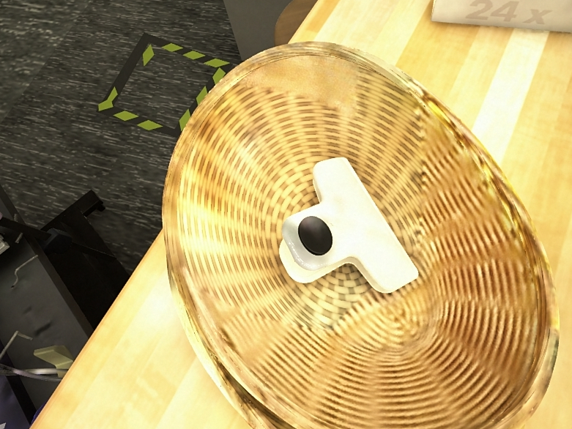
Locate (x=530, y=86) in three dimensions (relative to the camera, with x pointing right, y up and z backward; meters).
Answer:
(0.195, 0.103, -0.279)

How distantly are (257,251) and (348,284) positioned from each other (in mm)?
60

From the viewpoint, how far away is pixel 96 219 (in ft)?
4.744

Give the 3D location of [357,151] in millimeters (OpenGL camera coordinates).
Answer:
(47, 42, -236)

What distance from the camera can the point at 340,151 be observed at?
0.800 ft

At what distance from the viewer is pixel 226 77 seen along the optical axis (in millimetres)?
209

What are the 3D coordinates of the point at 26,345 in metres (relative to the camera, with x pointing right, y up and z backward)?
(-0.326, -0.163, -0.462)

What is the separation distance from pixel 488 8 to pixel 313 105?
194 millimetres

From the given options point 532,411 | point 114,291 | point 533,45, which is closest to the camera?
point 532,411

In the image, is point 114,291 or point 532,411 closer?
point 532,411

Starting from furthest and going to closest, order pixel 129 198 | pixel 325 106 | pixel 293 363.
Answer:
1. pixel 129 198
2. pixel 325 106
3. pixel 293 363

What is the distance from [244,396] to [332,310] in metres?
0.068

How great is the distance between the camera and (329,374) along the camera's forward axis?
0.184 m

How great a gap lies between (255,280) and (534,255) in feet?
0.465

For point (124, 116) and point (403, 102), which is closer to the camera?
point (403, 102)

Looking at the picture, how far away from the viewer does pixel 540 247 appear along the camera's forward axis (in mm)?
153

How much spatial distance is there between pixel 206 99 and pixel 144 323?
156mm

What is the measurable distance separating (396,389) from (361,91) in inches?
6.47

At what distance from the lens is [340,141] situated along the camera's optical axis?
0.239m

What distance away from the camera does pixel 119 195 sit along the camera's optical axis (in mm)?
1476

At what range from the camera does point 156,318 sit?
0.819 feet

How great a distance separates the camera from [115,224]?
56.11 inches

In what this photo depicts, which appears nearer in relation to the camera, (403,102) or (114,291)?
(403,102)
